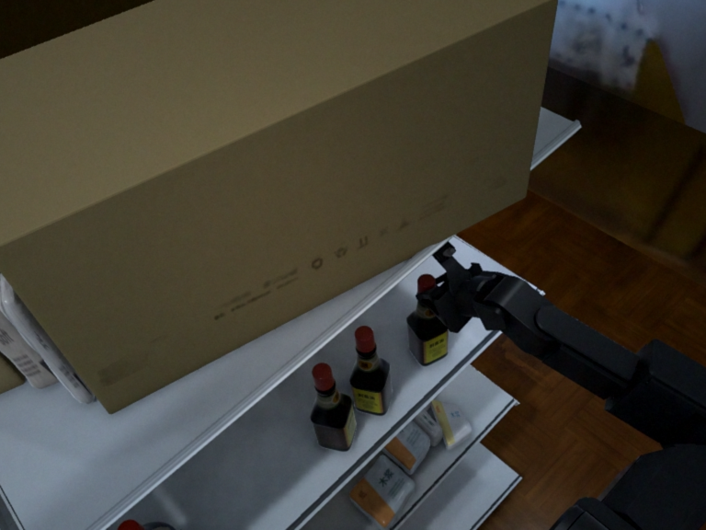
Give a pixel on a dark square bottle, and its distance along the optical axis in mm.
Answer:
(369, 374), 1086 mm

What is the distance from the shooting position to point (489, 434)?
2.09 m

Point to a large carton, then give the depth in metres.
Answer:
(286, 112), 0.608 metres

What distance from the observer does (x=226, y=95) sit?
25.01 inches

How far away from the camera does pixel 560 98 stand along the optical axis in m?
2.35

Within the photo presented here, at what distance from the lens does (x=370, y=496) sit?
4.884 ft

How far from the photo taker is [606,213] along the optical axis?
8.235 feet

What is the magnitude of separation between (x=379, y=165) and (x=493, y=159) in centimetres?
17.6

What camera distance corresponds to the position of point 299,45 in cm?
67.8

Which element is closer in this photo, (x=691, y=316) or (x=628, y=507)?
(x=628, y=507)

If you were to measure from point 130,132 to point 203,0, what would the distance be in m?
0.24

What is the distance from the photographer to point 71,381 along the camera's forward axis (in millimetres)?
721

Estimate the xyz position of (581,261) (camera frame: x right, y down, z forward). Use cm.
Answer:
(84.4, -1.2, 249.3)

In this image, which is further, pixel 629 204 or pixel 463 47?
pixel 629 204

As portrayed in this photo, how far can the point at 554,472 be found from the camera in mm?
1999

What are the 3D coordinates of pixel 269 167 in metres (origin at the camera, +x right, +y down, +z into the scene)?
(-0.080, -0.094, 0.633)

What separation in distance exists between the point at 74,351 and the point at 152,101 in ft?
0.86

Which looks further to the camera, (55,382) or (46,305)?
(55,382)

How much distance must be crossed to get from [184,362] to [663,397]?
24.24 inches
